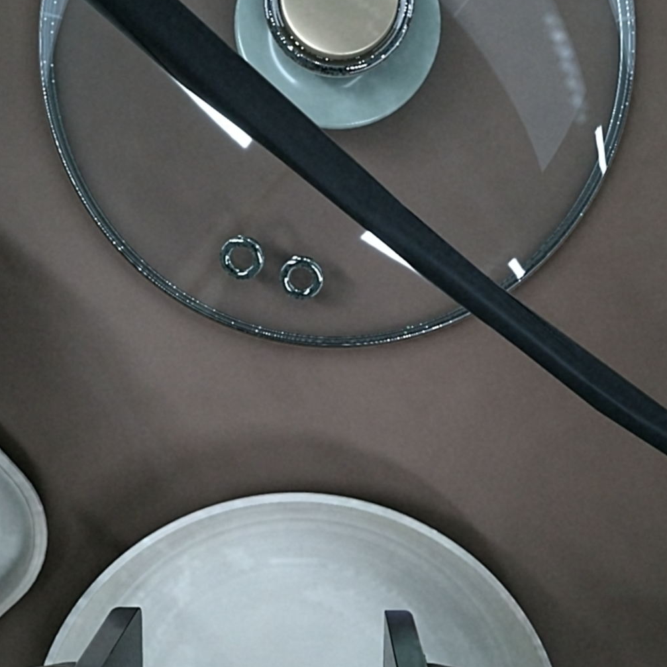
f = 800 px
[request] distance the point at (663,74) and the point at (573,495)
Measure in millimeters. Answer in a sentence.
[reply] They're about 167 mm apart.
[request] distance the point at (426,635) and the point at (50,597)
Measure in millimeters. Answer in a sentence.
[reply] They're about 151 mm apart.
[request] distance the point at (18,274) and the point at (654,43)
Measure in millimeters. Answer in a sentence.
[reply] They're about 262 mm apart.
[request] I want to know how far the point at (50,597) is from the camera. Measure in millimeters. Tell me briefly.
[reply] Depth: 319 mm.
[request] So how far away from us is the point at (663,74) in this picture? Measure in millimeters. Tell me briefly.
[reply] Approximately 313 mm.
